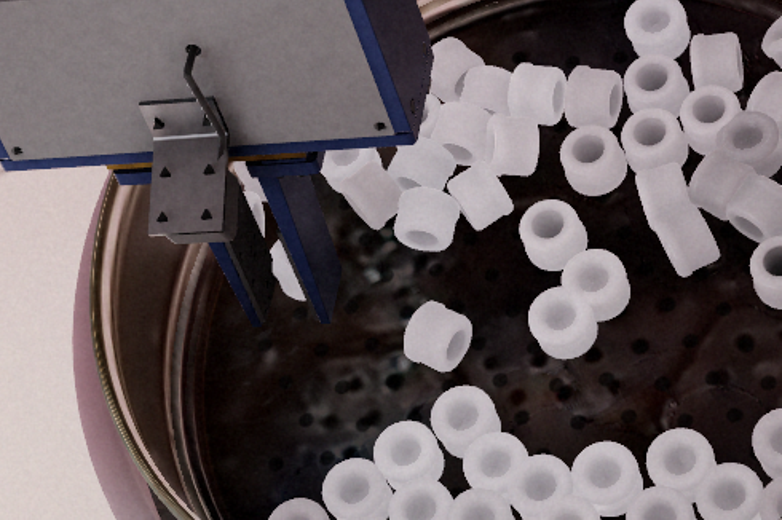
> Please work out how wide the white hollow cylinder located at (434,211) is. (in millimetres)
22
